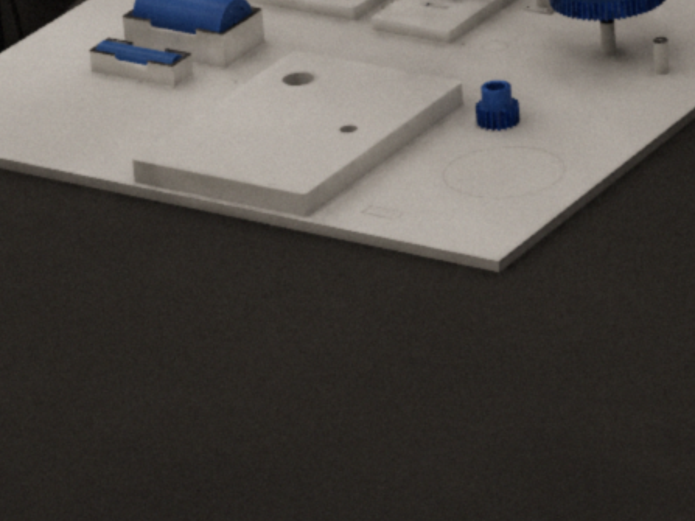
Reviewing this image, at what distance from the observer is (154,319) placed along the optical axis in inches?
82.61

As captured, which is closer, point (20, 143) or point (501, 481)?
point (501, 481)

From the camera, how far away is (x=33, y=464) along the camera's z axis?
6.482 ft

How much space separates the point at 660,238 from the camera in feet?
7.009

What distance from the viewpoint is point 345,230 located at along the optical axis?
2159mm

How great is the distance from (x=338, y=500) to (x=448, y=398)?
0.101 m

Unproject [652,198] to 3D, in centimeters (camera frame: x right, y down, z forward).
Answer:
(15.1, -3.1, 217.9)

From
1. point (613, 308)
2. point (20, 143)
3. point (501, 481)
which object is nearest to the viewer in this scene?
point (501, 481)

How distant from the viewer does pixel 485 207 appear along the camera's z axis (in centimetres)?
216.9

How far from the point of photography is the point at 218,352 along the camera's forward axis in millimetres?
2062

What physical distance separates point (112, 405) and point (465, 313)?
178 millimetres

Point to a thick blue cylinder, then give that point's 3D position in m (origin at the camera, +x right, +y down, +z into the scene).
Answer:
(179, 5), at (-0.090, -0.137, 2.360)

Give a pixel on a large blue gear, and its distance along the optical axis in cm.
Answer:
(600,2), 228.3 cm

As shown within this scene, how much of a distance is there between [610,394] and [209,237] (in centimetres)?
27.2

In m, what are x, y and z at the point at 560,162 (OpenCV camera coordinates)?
(0.107, -0.049, 2.210)

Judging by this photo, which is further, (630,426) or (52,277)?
(52,277)

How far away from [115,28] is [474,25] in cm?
20.0

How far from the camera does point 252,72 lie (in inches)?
92.28

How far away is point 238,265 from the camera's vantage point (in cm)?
214.5
